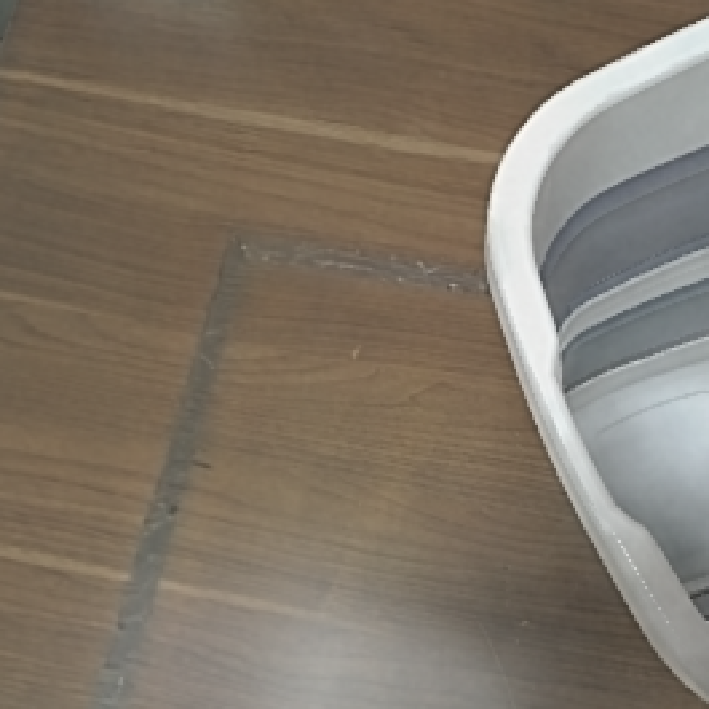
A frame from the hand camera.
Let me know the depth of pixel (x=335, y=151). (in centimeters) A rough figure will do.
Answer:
The depth is 49 centimeters.
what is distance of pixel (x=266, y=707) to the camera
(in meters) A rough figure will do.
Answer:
Close to 0.32 meters.
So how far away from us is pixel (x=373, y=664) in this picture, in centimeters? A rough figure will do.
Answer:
Close to 32 centimeters.
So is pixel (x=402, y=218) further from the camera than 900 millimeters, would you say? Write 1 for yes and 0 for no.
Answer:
0
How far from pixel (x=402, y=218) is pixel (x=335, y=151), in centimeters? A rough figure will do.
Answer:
Around 7 centimeters, point to point.
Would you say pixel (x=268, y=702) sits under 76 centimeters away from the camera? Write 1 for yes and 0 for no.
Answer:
1
